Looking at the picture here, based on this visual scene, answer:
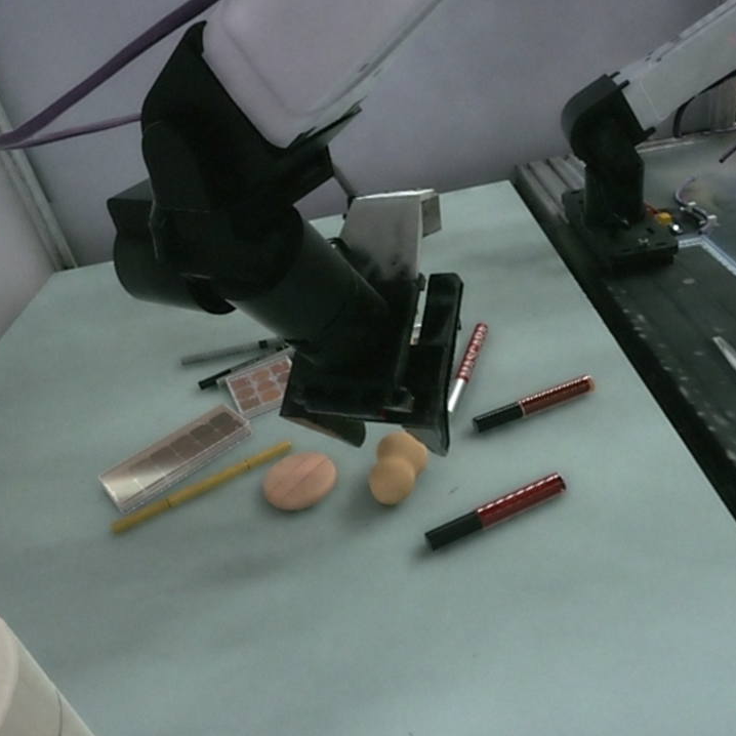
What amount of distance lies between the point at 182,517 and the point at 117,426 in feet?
0.55

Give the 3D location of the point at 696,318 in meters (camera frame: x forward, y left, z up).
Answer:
(0.619, -0.298, 0.045)

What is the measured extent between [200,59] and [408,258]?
0.615 ft

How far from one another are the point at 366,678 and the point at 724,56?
64.0cm

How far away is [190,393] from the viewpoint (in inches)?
26.87

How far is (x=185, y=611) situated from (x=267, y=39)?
362mm

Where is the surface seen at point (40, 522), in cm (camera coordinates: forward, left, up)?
(56.2, 27.0, -12.7)

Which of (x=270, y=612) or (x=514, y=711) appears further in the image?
(x=270, y=612)

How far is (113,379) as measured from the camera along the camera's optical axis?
0.74 metres

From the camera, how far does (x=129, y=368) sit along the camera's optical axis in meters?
0.75

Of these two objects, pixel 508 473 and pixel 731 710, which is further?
pixel 508 473

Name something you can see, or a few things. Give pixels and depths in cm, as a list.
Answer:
- gold pencil [181, 494]: 54.5 cm
- brown eyeshadow palette [187, 448]: 58.5 cm
- beige makeup sponge [393, 488]: 48.3 cm
- red cylinder [478, 331]: 64.6 cm
- round pink powder puff [305, 487]: 51.9 cm

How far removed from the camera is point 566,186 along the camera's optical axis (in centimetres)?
96.0

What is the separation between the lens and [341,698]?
38.4cm

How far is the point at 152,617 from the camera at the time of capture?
458 mm

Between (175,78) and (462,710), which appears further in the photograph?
(462,710)

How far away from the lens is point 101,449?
631 millimetres

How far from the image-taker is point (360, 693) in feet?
1.26
